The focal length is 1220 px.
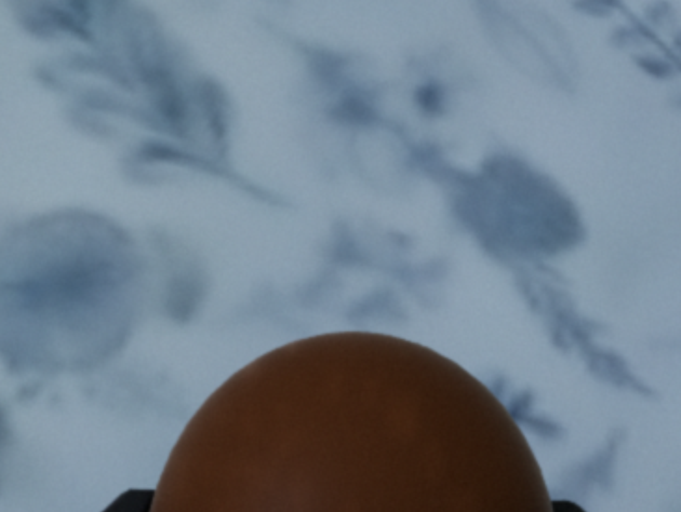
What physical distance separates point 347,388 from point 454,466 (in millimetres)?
11

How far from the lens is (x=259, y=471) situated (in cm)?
9.5

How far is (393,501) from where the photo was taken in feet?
0.302

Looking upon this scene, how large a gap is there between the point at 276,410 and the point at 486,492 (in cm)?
1.8

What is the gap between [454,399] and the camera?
10.0 centimetres

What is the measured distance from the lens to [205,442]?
10.0 cm

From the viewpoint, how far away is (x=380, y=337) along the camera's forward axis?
107 millimetres

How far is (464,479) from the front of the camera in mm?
95

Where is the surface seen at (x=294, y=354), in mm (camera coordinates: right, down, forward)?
(-4, 8, 104)

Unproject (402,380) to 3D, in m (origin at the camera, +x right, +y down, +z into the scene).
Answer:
(0.005, 0.010, 0.099)

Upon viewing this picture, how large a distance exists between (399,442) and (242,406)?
14mm

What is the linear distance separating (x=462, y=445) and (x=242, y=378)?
20mm

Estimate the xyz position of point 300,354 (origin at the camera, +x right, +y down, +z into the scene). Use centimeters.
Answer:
(-0.3, 0.8, 10.3)

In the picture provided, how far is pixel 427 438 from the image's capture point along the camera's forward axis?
0.096m

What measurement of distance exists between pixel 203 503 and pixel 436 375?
2.2cm

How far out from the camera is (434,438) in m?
0.096

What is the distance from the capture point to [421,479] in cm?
9.3
